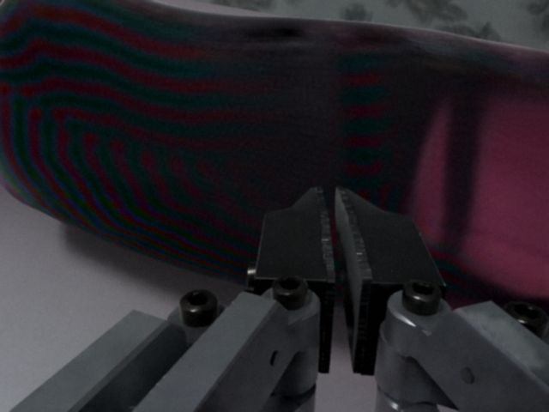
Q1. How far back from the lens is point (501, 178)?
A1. Close to 0.196 m.

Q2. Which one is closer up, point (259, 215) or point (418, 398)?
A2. Point (418, 398) is closest.

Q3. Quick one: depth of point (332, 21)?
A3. About 0.236 m from the camera.

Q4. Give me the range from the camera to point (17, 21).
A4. The camera is 0.241 m from point (17, 21).

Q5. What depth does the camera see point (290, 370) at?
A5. About 0.068 m.

